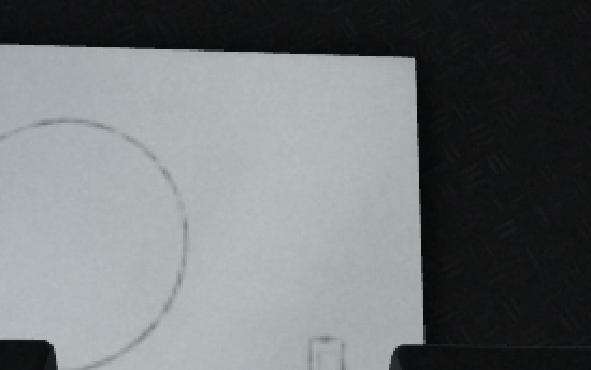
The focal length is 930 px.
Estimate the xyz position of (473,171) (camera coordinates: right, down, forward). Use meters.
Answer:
(0.046, -0.004, 0.243)

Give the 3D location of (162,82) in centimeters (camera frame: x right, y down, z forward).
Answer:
(-3.4, -2.6, 23.6)

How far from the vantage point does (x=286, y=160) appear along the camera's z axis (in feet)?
0.769

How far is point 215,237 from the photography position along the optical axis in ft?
0.751

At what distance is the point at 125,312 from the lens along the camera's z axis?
0.733 feet

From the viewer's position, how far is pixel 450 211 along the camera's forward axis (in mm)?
241

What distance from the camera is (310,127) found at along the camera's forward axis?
236 millimetres

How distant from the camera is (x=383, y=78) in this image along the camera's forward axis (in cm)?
24.1

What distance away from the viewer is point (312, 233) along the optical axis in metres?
0.231

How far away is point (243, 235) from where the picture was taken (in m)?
0.230

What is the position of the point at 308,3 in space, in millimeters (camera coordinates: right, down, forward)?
(3, -50, 250)

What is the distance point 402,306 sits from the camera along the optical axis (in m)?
0.229
